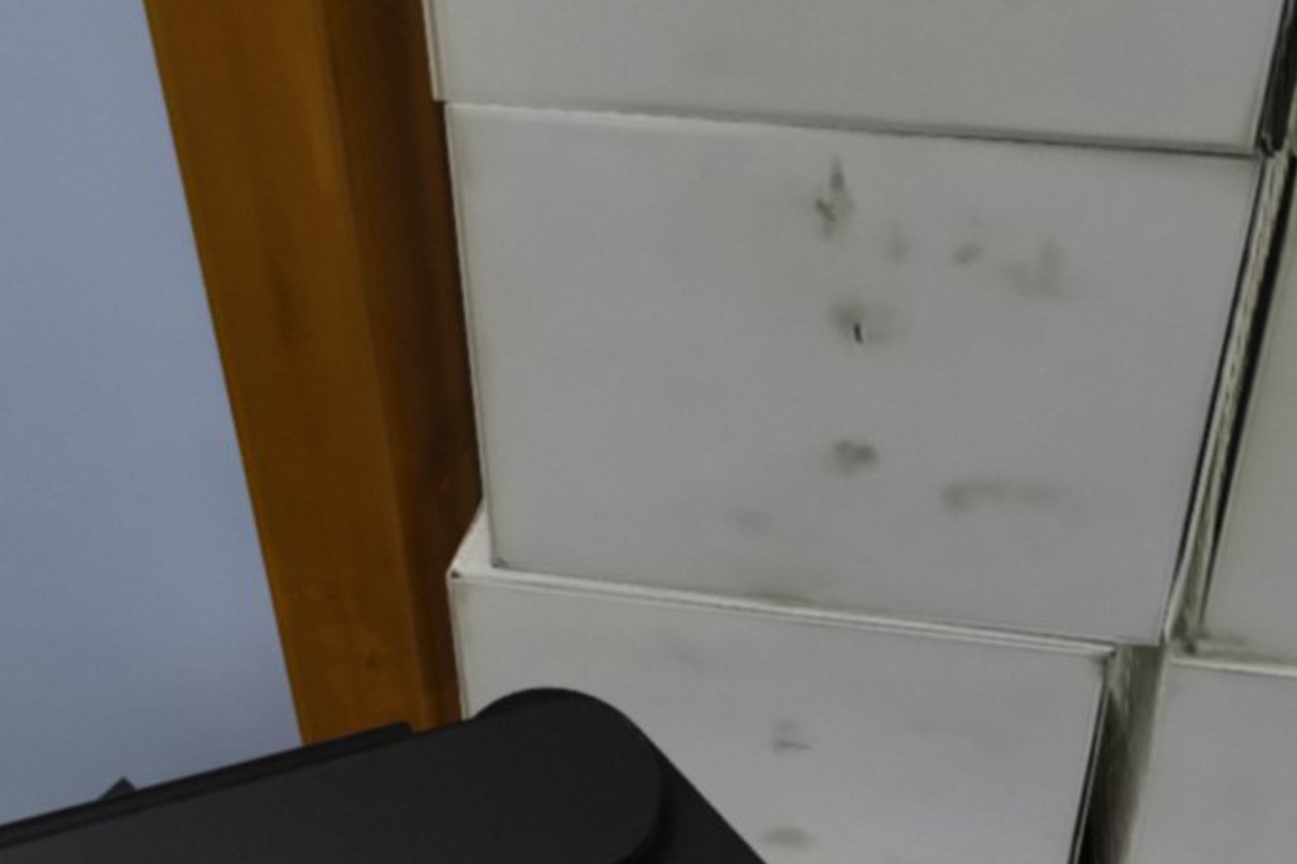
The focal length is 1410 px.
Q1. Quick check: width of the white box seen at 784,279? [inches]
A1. Probably around 11.3 inches.

